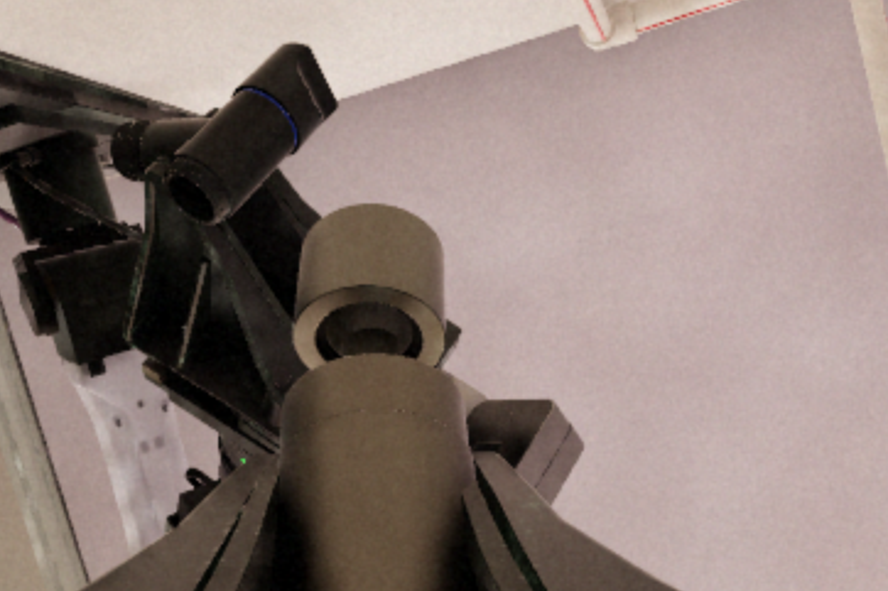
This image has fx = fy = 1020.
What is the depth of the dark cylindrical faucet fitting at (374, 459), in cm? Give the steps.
True size: about 2.6 cm
Edges: (277, 459), (473, 459)
Apparent size = 473 - 277 = 196 px
Depth = focal length * true size / apparent size = 1020 * 2.6 / 196 = 13.5 cm
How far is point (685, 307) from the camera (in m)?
0.934
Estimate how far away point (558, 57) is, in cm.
91.9
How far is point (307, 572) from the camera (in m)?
0.119
